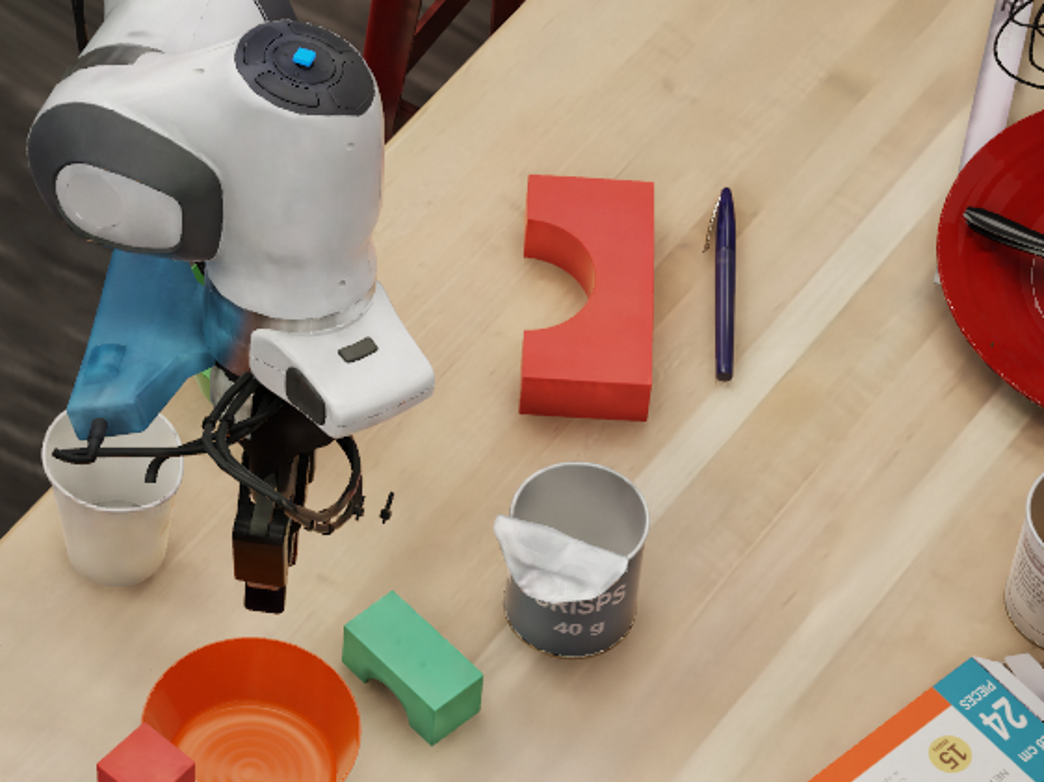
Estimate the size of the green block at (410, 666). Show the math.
Actual span ≈ 8.4 cm
Edge pixels: (356, 615), (468, 720)
Span in the image = sqrt((468 - 356)^2 + (720 - 615)^2) = 154 px
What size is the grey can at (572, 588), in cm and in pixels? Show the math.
Actual span ≈ 11.3 cm
Edge pixels: (572, 460), (572, 659)
Span in the image = 659 - 460 = 199 px
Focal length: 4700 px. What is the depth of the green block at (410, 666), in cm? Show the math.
Depth = focal length * actual span / span in the image = 4700 * 8.4 / 154 = 256.4 cm
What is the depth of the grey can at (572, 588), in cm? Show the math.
Depth = focal length * actual span / span in the image = 4700 * 11.3 / 199 = 266.9 cm
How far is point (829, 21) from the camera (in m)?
2.904
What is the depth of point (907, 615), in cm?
264.6
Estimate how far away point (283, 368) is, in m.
2.368
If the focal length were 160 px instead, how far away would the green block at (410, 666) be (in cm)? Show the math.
Depth = focal length * actual span / span in the image = 160 * 8.4 / 154 = 8.7 cm
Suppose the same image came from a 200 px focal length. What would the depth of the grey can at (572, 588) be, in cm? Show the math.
Depth = focal length * actual span / span in the image = 200 * 11.3 / 199 = 11.4 cm
